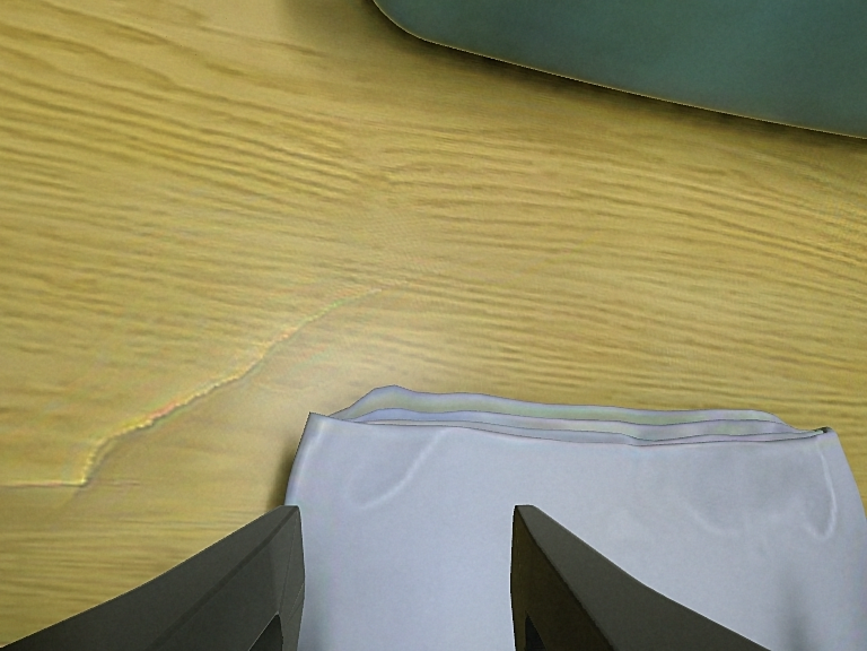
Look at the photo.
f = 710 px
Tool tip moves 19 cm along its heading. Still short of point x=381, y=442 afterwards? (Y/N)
N.
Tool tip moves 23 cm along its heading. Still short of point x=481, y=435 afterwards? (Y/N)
N.
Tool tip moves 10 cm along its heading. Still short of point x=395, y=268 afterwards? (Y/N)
Y.
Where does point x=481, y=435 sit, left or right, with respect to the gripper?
Easy: right.
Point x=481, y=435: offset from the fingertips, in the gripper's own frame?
Shift 1.7 cm right, 3.7 cm down and 10.0 cm forward.
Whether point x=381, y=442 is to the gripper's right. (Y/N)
N.
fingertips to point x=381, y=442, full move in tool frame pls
In the end effector's own frame, reaching point x=381, y=442 takes a move of 1.1 cm left, 3.5 cm down and 9.2 cm forward.
